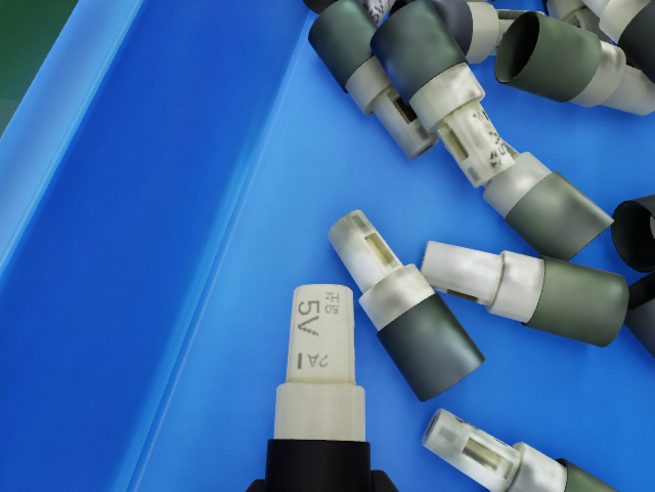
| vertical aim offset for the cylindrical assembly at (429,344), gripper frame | up by 2 cm |
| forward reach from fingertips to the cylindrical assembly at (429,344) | 3 cm |
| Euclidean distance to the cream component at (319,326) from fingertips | 4 cm |
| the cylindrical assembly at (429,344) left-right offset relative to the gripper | right by 3 cm |
